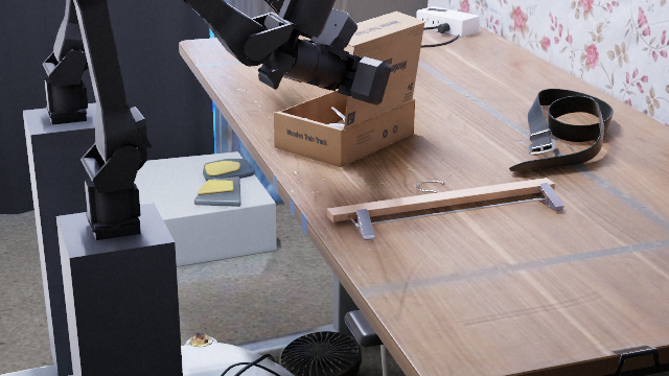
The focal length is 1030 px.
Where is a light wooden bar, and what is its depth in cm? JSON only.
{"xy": [477, 192], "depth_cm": 151.3}
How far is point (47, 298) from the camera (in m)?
1.958
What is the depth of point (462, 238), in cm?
140.6
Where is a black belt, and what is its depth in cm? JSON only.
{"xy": [540, 133], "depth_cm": 175.2}
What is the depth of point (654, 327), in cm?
119.1
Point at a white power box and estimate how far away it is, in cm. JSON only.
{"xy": [450, 18], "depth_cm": 240.5}
